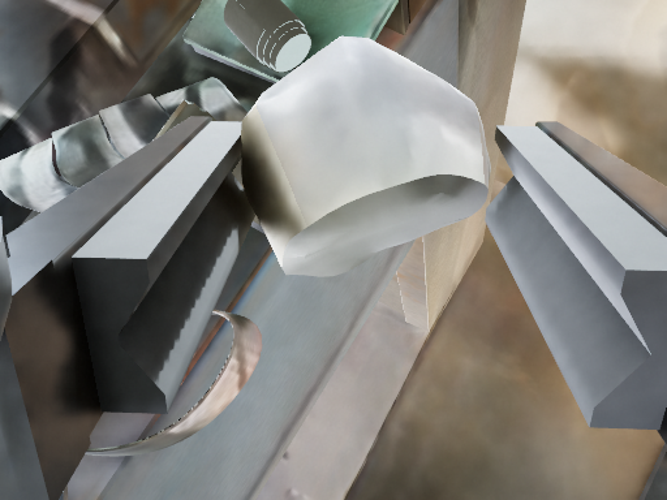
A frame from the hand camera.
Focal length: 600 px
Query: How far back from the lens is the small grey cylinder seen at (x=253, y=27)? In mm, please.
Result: The small grey cylinder seen at (x=253, y=27) sits about 334 mm away.
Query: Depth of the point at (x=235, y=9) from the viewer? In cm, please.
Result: About 34.0 cm from the camera.
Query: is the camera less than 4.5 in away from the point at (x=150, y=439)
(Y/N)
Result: N
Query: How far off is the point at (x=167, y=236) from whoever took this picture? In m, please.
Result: 0.065 m, roughly.
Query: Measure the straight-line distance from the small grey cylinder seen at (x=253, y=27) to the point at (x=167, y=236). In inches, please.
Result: Around 11.7 in, point to point.
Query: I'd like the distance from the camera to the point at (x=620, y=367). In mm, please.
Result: Roughly 64 mm from the viewpoint.
